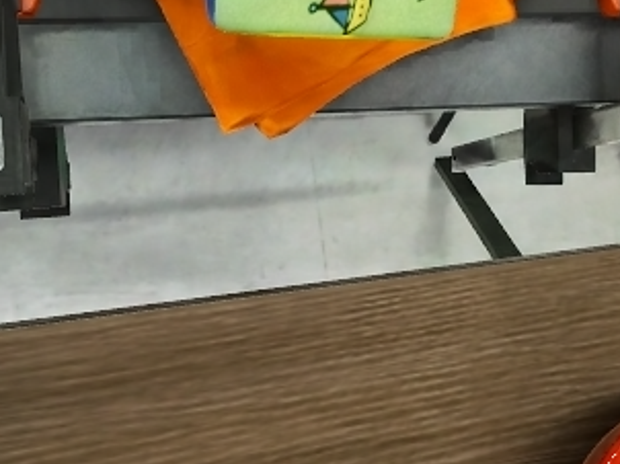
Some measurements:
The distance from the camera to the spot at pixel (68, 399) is 0.31 m.
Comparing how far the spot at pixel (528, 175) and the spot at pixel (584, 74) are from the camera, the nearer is the spot at pixel (584, 74).
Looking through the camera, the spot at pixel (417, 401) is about 0.34 m away.
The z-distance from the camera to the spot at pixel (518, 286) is 0.35 m.
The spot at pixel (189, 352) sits 0.32 m from the camera.
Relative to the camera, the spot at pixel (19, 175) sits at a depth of 0.26 m.
